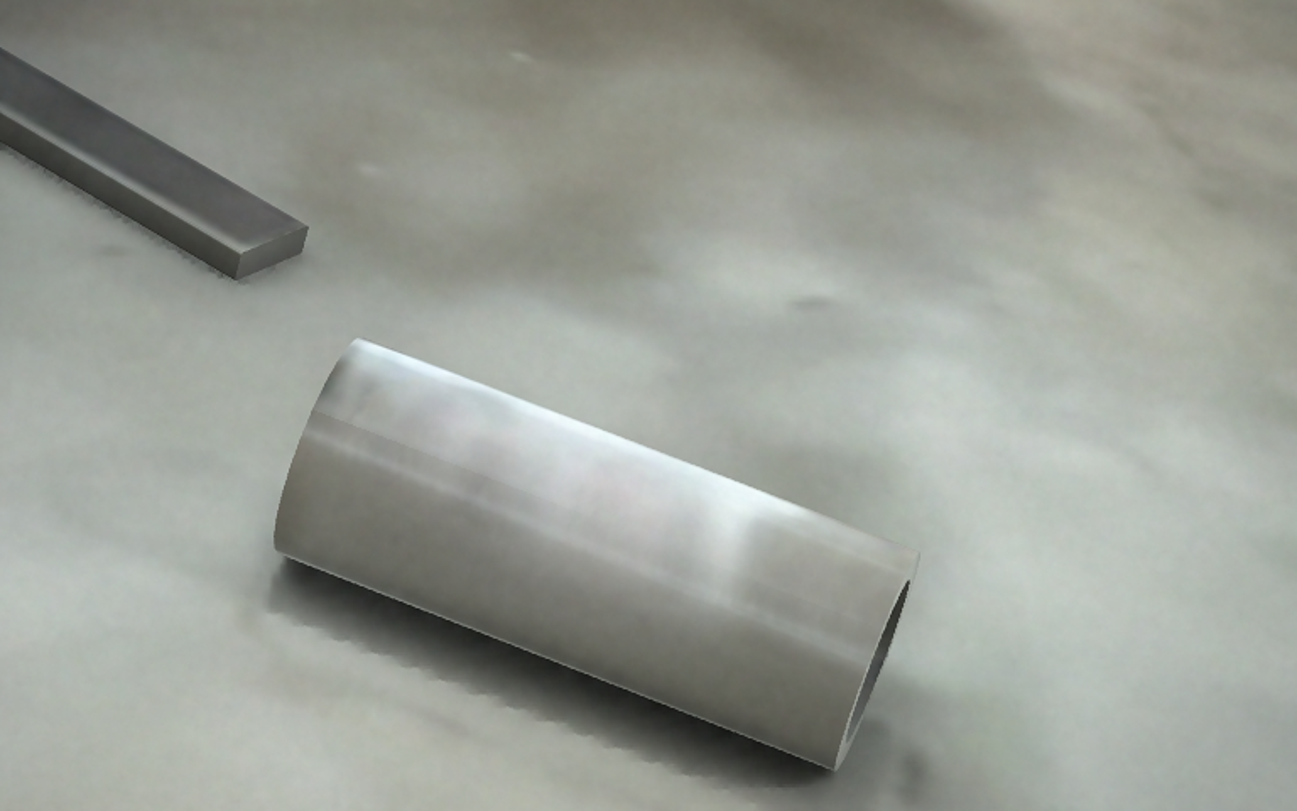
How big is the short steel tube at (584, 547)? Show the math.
Physical size ≈ 8.4 cm
Edge pixels: (300, 437), (884, 664)
Size in pixels = sqrt((884 - 300)^2 + (664 - 437)^2) = 627 px
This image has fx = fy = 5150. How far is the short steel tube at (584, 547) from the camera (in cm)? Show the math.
Distance from the camera = focal length * physical size / size in pixels = 5150 * 8.4 / 627 = 69.0 cm
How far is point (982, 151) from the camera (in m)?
0.886
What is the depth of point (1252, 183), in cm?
90.5
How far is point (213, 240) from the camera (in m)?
0.775
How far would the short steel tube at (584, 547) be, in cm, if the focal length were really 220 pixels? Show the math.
Distance from the camera = focal length * physical size / size in pixels = 220 * 8.4 / 627 = 2.9 cm
